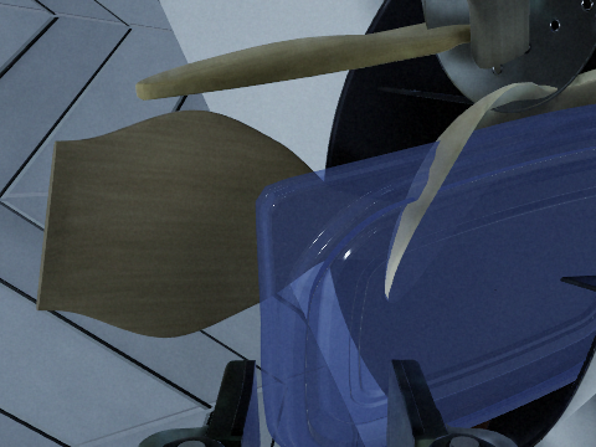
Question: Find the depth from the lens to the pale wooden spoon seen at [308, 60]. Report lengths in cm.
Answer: Maybe 15 cm.

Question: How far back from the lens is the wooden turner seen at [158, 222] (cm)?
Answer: It's about 21 cm away.

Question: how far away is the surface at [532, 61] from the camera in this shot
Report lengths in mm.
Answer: Looks like 221 mm.

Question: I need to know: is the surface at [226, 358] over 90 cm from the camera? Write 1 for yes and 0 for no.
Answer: 0

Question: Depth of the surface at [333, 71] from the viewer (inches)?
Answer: Depth: 6 in.

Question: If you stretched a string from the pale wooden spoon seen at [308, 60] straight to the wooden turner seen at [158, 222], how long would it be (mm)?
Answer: approx 78 mm

